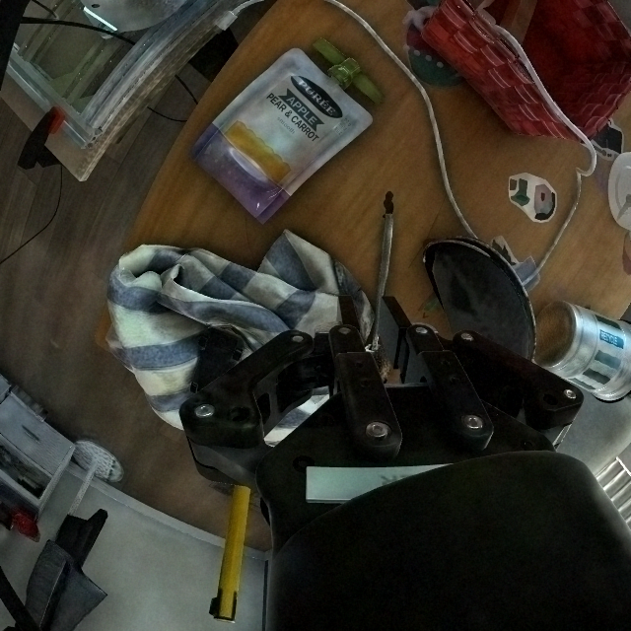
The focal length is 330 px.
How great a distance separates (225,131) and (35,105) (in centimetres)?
51.1

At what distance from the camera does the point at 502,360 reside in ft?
0.35

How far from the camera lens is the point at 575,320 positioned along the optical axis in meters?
0.23

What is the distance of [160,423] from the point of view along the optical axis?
152.6 centimetres

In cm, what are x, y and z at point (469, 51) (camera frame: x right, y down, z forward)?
(10.1, -17.2, 14.8)

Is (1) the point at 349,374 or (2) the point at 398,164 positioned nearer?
(1) the point at 349,374

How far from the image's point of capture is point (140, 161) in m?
1.00

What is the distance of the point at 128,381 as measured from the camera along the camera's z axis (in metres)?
1.41

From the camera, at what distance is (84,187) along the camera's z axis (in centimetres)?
102.0

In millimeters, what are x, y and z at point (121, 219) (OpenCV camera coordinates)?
(-758, -376, 1091)

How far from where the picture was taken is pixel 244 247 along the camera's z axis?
0.813ft

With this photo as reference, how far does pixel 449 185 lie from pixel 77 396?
1958 mm

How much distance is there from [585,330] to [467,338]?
0.680 feet

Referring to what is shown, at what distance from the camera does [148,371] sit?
21.2 centimetres

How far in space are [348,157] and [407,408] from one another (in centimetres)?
19.6

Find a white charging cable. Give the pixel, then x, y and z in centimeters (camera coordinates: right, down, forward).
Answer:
(531, 72), at (11.1, -12.5, 10.9)

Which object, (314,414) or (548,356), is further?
(548,356)

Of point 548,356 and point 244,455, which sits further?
point 548,356
